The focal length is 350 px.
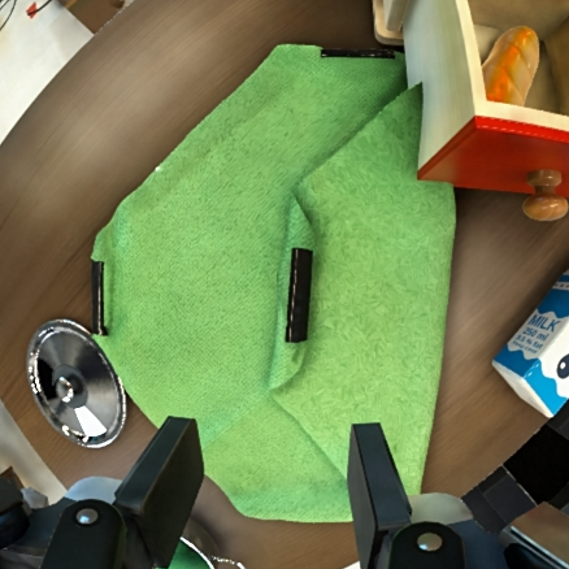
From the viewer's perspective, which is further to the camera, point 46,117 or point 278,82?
point 46,117

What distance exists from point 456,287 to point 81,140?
26.9cm

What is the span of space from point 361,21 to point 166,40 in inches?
5.41

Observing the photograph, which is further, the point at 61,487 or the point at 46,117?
the point at 61,487

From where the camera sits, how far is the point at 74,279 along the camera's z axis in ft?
0.706

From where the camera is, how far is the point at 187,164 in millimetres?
199

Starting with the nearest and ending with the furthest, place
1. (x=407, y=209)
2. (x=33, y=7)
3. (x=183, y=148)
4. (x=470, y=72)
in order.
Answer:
(x=470, y=72)
(x=407, y=209)
(x=183, y=148)
(x=33, y=7)

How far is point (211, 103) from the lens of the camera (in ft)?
0.643

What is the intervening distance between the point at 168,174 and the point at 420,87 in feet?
0.500

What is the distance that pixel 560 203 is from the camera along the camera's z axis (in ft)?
0.380

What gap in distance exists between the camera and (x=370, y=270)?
0.610 ft

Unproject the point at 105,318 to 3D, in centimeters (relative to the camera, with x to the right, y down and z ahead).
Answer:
(-11.5, 2.4, 20.6)

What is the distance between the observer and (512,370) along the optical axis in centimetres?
16.1

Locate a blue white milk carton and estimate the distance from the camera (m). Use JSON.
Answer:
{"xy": [546, 341], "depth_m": 0.151}

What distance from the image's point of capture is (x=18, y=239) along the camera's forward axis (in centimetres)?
22.0

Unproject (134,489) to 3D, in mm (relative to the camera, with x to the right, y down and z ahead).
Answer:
(-29, 40, 57)

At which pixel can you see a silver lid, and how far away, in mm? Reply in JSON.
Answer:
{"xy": [70, 376], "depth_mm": 217}

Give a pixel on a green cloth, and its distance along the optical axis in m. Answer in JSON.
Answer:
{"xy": [312, 198], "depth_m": 0.189}

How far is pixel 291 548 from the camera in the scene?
21.3cm

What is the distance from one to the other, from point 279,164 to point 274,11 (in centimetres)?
11.6
